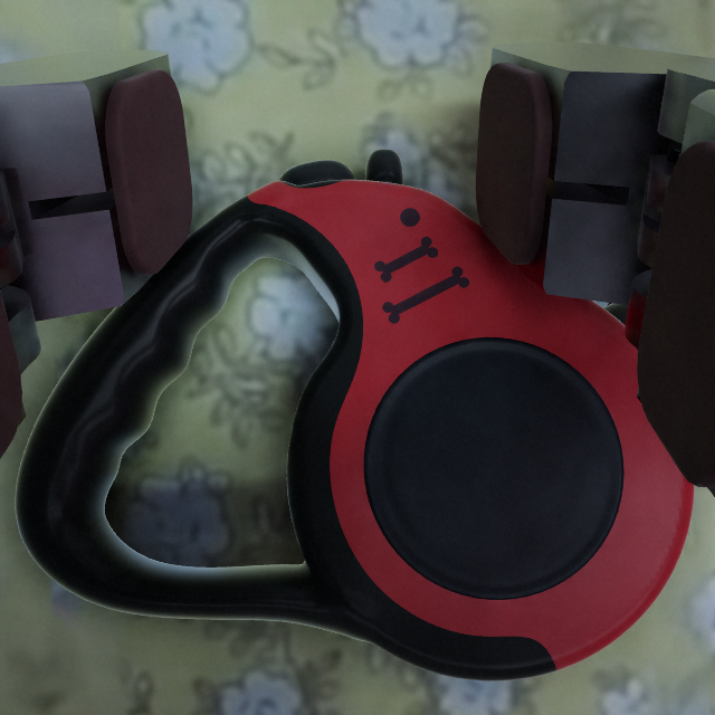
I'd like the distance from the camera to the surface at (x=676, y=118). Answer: 8.9 centimetres
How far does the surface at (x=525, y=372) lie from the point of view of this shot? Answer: 13.8 centimetres
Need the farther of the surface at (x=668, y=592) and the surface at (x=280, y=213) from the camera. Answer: The surface at (x=668, y=592)
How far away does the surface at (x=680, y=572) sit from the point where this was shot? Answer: 17.3 centimetres
